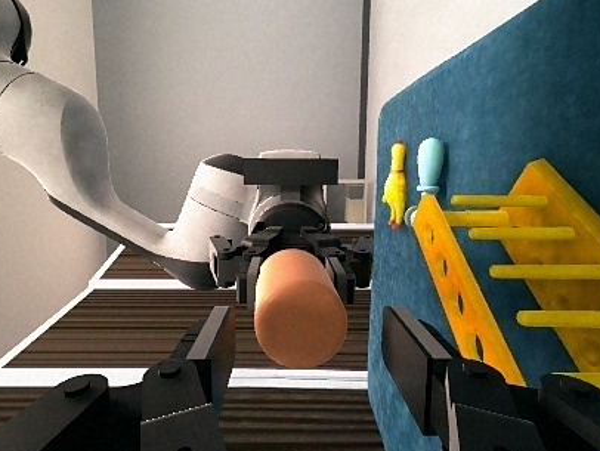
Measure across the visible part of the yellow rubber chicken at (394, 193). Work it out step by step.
Physical span ≈ 14.8 cm
Edges: (394, 143), (394, 229)
Apparent span = 229 - 143 = 86 px
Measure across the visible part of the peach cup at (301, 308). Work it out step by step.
Physical span ≈ 3.5 cm
Edges: (255, 308), (343, 308)
Apparent span = 343 - 255 = 88 px
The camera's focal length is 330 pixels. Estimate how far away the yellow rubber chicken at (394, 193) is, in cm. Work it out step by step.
Depth = focal length * physical span / apparent span = 330 * 14.8 / 86 = 56.8 cm
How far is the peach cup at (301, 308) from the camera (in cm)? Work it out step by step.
Depth = focal length * physical span / apparent span = 330 * 3.5 / 88 = 13.1 cm
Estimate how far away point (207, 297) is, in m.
1.285
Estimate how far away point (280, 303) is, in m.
0.127
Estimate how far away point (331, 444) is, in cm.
73.0
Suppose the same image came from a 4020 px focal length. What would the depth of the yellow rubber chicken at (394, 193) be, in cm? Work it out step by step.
Depth = focal length * physical span / apparent span = 4020 * 14.8 / 86 = 691.8 cm
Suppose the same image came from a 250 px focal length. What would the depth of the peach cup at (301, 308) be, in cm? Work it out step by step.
Depth = focal length * physical span / apparent span = 250 * 3.5 / 88 = 9.9 cm
